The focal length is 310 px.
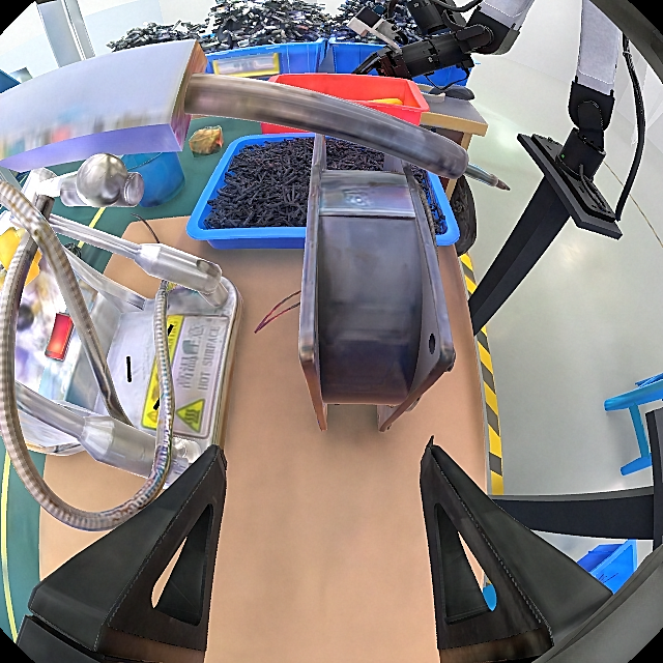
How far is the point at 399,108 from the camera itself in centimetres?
26.0

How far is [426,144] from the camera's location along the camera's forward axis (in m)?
0.083

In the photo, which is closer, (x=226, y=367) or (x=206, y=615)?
(x=206, y=615)

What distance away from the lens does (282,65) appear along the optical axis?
41.3cm

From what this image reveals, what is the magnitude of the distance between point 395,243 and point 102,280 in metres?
0.201

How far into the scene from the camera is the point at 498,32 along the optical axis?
0.220 metres

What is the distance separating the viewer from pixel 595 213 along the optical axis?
277mm

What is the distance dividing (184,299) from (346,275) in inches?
6.08

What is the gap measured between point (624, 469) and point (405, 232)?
1460 millimetres

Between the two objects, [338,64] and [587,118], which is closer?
[587,118]

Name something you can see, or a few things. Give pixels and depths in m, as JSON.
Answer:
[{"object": "soldering station", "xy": [148, 120], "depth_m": 0.053}, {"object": "blue plastic stool", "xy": [647, 387], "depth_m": 0.683}, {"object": "black cooling fan", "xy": [405, 334], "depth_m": 0.090}]

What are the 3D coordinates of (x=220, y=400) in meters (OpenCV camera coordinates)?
(-0.065, 0.040, 0.168)

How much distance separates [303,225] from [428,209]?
0.147m

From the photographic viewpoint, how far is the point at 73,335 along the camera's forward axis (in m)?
0.147

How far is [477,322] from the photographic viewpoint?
2.267 ft

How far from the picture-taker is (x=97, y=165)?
0.054m

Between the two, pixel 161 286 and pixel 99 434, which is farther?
pixel 161 286

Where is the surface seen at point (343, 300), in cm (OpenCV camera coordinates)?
(0.3, -0.9, 8.8)
